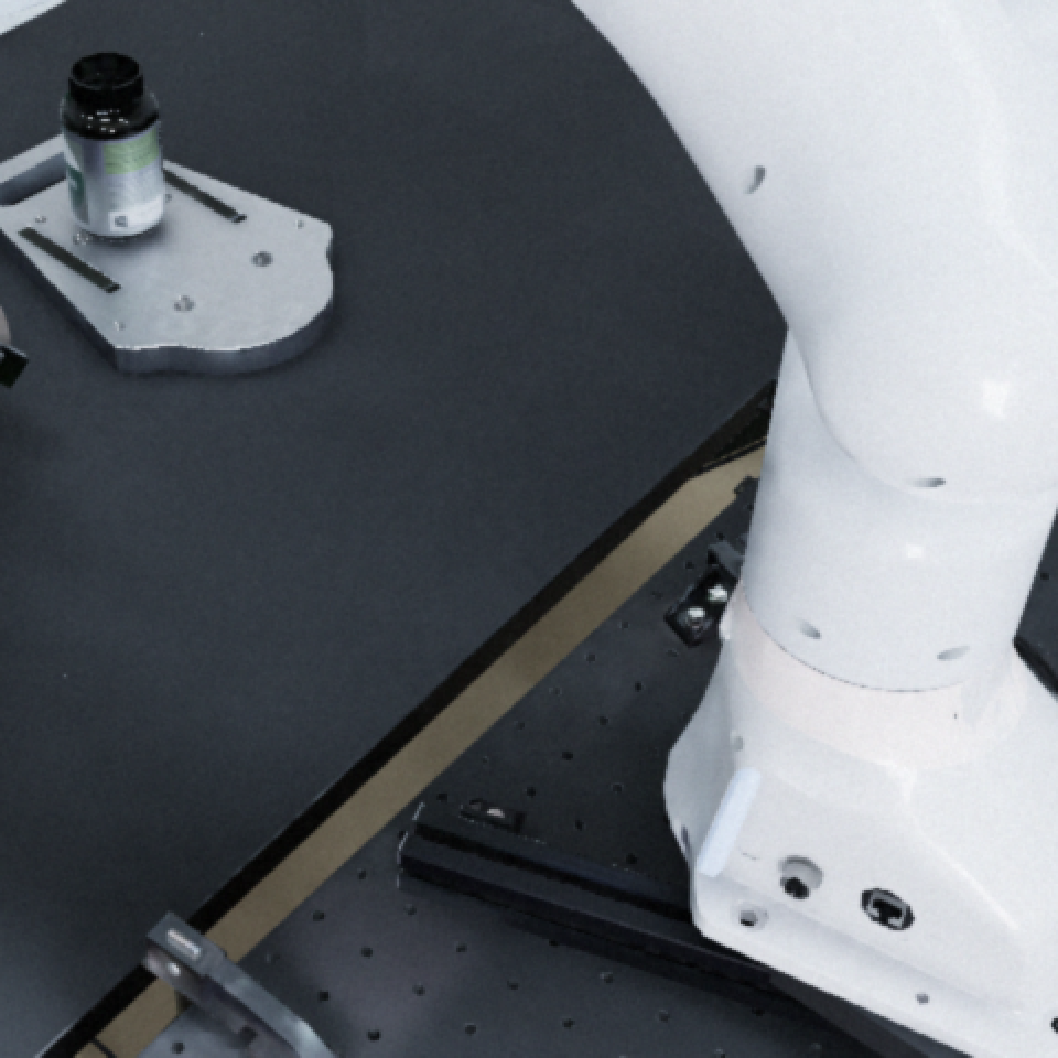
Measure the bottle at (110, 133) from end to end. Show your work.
Physical span ≈ 12.3 cm
Endpoints: (102, 50), (121, 239)
Apparent span = √((121 - 102)² + (239 - 50)²) = 190 px
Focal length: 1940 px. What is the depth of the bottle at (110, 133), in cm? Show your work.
Depth = focal length × physical span / apparent span = 1940 × 12.3 / 190 = 125.6 cm
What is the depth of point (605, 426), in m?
1.204
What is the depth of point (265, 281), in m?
1.270
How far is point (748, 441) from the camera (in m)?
2.306
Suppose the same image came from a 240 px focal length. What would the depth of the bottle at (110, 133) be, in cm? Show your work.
Depth = focal length × physical span / apparent span = 240 × 12.3 / 190 = 15.5 cm
